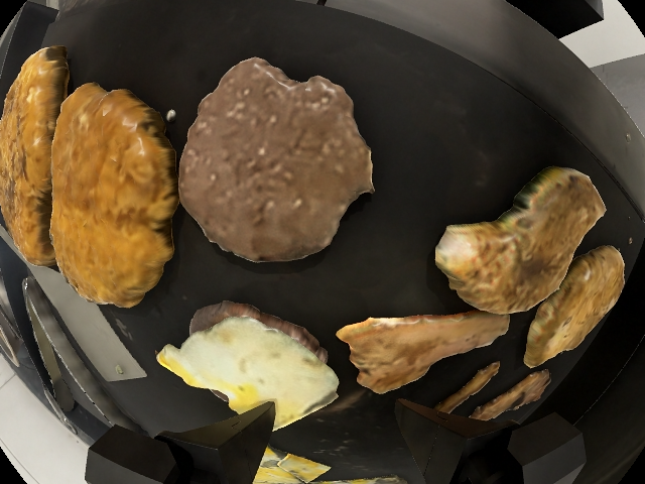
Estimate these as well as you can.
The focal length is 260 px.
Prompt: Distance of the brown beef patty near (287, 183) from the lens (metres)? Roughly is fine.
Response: approximately 0.11 metres

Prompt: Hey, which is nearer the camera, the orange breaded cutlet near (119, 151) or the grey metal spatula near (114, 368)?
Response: the orange breaded cutlet

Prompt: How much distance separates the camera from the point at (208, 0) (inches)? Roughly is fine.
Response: approximately 4 inches

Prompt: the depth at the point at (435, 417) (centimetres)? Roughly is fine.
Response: approximately 9 centimetres

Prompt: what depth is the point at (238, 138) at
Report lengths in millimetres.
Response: approximately 108 millimetres

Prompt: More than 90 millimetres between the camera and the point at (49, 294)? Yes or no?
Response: yes

